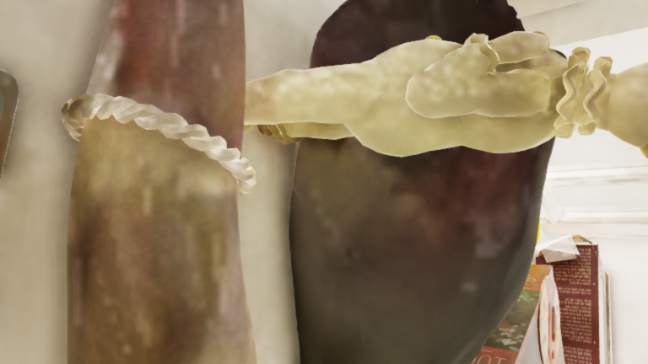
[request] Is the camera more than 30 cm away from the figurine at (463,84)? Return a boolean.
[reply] False
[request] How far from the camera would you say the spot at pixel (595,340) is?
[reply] 57.7 cm
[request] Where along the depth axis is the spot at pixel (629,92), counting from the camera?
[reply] 11.7 cm
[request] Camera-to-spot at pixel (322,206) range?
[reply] 21.2 cm
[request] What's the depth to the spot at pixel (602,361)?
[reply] 57.2 cm
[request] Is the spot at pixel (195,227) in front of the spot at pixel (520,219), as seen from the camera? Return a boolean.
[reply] True
